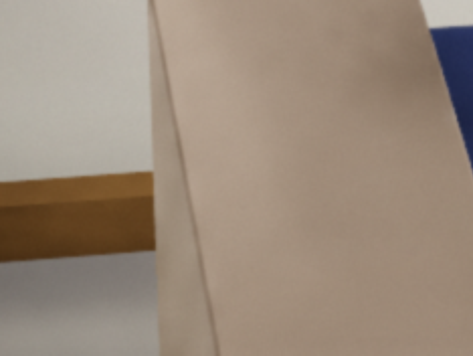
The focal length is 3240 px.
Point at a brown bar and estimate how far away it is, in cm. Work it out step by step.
Pixel: (73, 203)
Endpoints: (55, 178), (61, 258)
Apparent size = √((61 − 55)² + (258 − 178)²) = 80 px
Real size ≈ 1.5 cm
Depth = focal length × real size / apparent size = 3240 × 1.5 / 80 = 60.8 cm
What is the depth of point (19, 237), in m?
0.605
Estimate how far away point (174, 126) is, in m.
0.510
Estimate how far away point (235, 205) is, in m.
0.493
